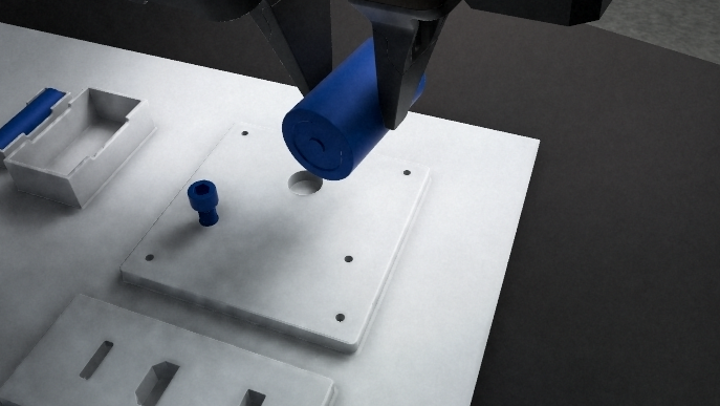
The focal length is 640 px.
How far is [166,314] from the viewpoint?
0.27m

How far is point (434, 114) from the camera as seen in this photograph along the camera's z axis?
0.38m

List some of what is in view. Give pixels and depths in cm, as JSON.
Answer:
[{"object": "blue small fastener", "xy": [201, 200], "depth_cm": 28.1}, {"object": "blue thin rod", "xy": [21, 122], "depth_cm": 33.9}, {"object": "blue thick cylinder", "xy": [351, 122], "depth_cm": 23.5}]

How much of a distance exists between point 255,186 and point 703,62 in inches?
11.76

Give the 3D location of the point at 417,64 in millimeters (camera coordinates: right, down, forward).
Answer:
(21, -50, 231)

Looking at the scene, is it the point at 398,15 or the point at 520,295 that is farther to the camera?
the point at 520,295

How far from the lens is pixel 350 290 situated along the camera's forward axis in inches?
10.61

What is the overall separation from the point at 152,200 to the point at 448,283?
150 millimetres

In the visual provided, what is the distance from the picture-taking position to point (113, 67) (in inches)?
15.68

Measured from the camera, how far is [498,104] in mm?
381

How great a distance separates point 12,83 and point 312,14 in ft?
0.78

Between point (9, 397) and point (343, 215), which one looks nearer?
point (9, 397)

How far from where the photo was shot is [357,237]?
0.29 m

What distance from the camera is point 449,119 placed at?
0.37m

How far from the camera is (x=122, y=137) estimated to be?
1.082 ft

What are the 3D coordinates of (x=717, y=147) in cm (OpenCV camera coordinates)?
(19.6, -3.1, 35.3)

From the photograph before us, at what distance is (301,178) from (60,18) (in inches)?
10.05

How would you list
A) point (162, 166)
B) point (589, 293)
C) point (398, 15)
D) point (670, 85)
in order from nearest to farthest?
point (398, 15), point (589, 293), point (162, 166), point (670, 85)
